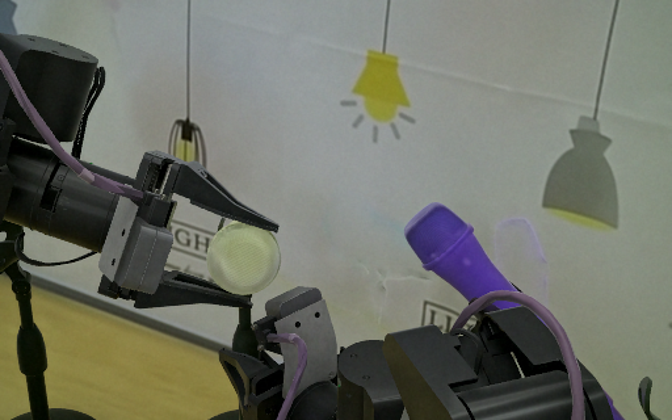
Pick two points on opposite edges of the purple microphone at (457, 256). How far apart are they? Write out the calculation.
True size ≈ 4.1 cm
Edges: (435, 272), (479, 242)
Apparent size = sqrt((479 - 435)^2 + (272 - 242)^2) = 53 px
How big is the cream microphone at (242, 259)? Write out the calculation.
True size ≈ 5.3 cm
Edges: (207, 248), (277, 270)
Apparent size = sqrt((277 - 207)^2 + (270 - 248)^2) = 73 px
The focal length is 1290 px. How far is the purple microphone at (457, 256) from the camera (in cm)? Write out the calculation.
Depth = focal length * true size / apparent size = 1290 * 4.1 / 53 = 99.8 cm
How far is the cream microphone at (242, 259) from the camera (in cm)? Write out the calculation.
Depth = focal length * true size / apparent size = 1290 * 5.3 / 73 = 93.7 cm
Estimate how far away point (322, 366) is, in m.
1.041
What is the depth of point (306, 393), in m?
1.034
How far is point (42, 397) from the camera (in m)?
1.127
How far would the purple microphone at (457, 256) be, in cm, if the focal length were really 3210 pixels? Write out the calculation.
Depth = focal length * true size / apparent size = 3210 * 4.1 / 53 = 248.3 cm
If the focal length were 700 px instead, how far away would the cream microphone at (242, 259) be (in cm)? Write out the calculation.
Depth = focal length * true size / apparent size = 700 * 5.3 / 73 = 50.8 cm
